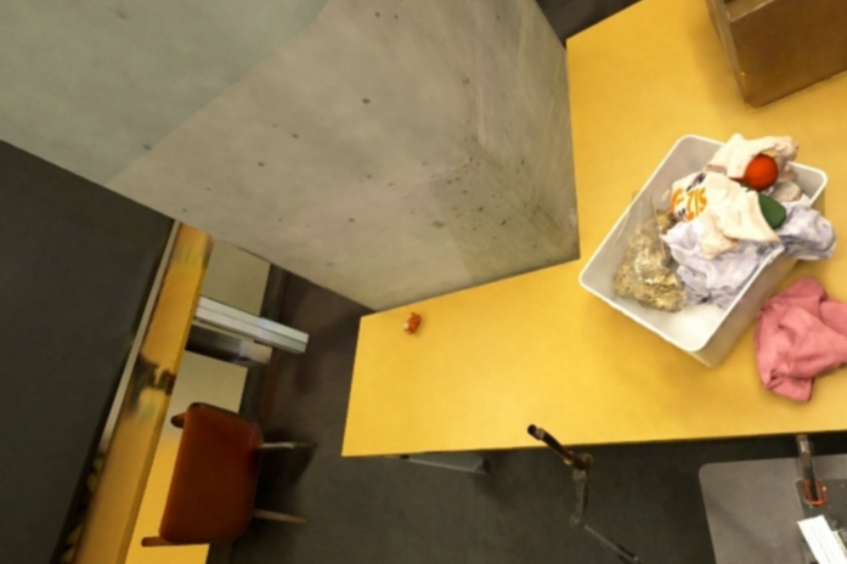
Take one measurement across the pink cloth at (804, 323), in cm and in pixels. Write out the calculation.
True size ≈ 17.2 cm
Opposite edges: (783, 290), (833, 368)
Size in the image = √((833 - 783)² + (368 - 290)²) = 93 px
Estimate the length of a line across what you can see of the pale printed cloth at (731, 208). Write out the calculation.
True size ≈ 22.5 cm
Opposite edges: (729, 250), (735, 133)
Size in the image = √((735 - 729)² + (250 - 133)²) = 117 px
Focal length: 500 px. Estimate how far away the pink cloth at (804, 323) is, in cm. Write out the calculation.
Depth = focal length × true size / size in the image = 500 × 17.2 / 93 = 92.5 cm
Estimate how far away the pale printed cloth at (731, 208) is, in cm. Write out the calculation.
Depth = focal length × true size / size in the image = 500 × 22.5 / 117 = 96.2 cm
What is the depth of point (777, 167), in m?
0.873
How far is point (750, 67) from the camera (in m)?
1.034
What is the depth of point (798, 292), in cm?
93.1
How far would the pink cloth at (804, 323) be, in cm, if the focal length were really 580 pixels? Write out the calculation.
Depth = focal length × true size / size in the image = 580 × 17.2 / 93 = 107.3 cm
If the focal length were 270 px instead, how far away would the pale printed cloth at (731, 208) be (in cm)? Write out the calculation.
Depth = focal length × true size / size in the image = 270 × 22.5 / 117 = 51.9 cm
